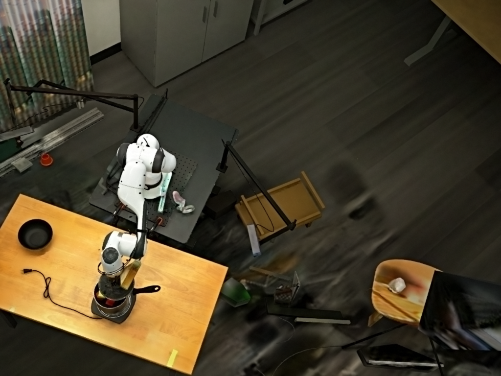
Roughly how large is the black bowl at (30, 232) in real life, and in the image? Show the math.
Physical size: about 16.8 cm
Opposite edges: (23, 246), (47, 222)
Apparent size = sqrt((47 - 23)^2 + (246 - 222)^2) = 34 px
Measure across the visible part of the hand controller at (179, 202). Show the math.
Physical size: about 12.7 cm
Opposite edges: (173, 196), (190, 211)
Apparent size = sqrt((190 - 173)^2 + (211 - 196)^2) = 23 px
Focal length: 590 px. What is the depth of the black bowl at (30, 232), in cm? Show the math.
Depth = focal length * physical size / apparent size = 590 * 16.8 / 34 = 291.5 cm
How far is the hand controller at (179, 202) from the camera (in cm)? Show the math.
Depth = focal length * physical size / apparent size = 590 * 12.7 / 23 = 325.8 cm
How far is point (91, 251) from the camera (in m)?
3.14
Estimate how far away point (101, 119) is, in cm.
435.1
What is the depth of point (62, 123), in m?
4.30
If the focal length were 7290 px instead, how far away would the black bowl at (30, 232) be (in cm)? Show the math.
Depth = focal length * physical size / apparent size = 7290 * 16.8 / 34 = 3602.1 cm
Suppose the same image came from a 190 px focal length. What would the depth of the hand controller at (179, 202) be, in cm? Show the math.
Depth = focal length * physical size / apparent size = 190 * 12.7 / 23 = 104.9 cm
